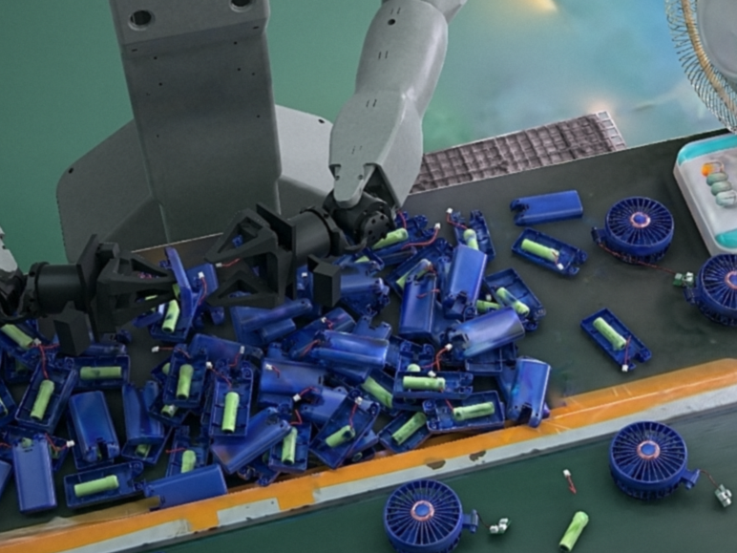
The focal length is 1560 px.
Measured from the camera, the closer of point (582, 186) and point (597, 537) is point (597, 537).
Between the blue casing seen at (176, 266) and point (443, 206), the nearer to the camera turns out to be the blue casing seen at (176, 266).
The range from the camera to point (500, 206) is 2.05 m.
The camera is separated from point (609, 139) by 2.70 m.
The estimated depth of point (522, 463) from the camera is 1.79 m.
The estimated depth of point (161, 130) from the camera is 2.05 m.
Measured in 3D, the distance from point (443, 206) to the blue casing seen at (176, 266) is 0.47 m.
